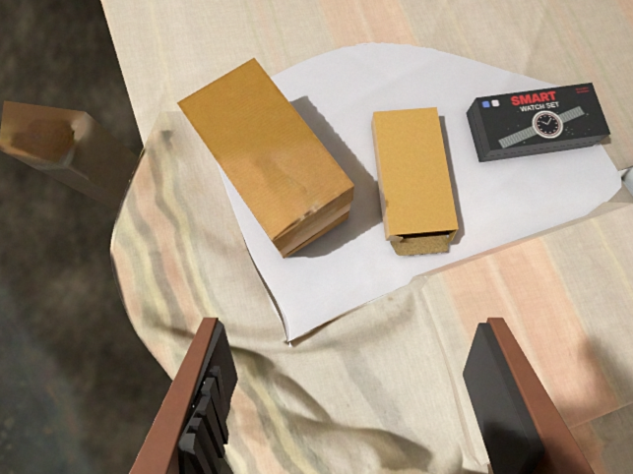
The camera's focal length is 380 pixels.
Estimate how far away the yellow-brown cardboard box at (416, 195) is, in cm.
59.2
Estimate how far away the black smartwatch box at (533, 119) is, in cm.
58.6
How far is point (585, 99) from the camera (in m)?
0.596
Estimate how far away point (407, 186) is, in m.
0.564
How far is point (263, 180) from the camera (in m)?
0.445
